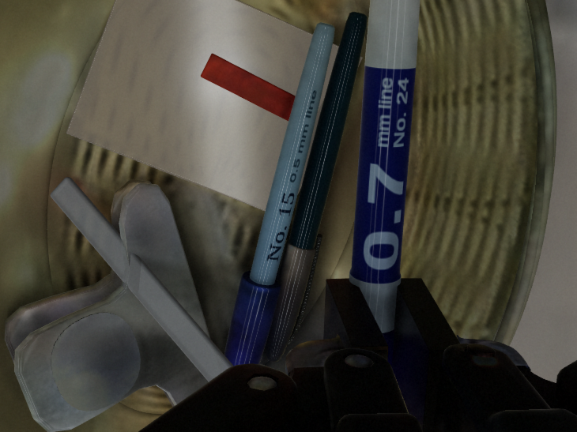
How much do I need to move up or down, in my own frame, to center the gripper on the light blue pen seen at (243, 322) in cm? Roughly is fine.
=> 3 cm down
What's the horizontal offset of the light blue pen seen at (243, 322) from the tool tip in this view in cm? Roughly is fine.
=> 3 cm to the left
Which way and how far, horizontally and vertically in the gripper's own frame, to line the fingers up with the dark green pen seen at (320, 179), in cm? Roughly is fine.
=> 1 cm to the left; 2 cm up
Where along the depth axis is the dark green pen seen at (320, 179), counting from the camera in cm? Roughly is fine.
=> ~22 cm
